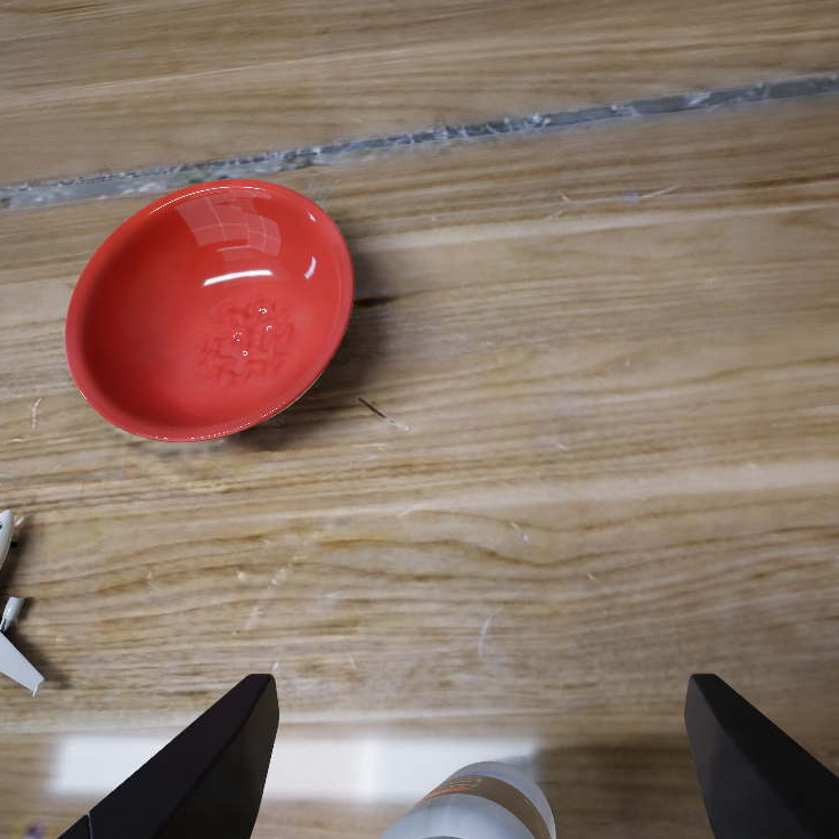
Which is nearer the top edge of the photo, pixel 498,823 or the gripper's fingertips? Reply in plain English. The gripper's fingertips are closer to the top edge than pixel 498,823.
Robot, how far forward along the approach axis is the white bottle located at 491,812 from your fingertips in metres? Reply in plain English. Along the gripper's pointing direction, the white bottle located at 491,812 lies ahead of the fingertips by 0.060 m.
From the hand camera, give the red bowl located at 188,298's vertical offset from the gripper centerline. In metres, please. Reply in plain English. In the eye-in-hand camera, the up/down gap between the gripper's aim and the red bowl located at 188,298 is 0.009 m up.
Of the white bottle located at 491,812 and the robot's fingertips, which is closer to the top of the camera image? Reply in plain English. The robot's fingertips are nearer the top of the camera image than the white bottle located at 491,812.
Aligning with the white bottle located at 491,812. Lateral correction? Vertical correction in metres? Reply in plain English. The planar move that aligns the end effector with the white bottle located at 491,812 is 0.004 m to the right and 0.100 m down.
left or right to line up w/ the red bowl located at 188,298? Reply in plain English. The red bowl located at 188,298 is positioned to the gripper's left.
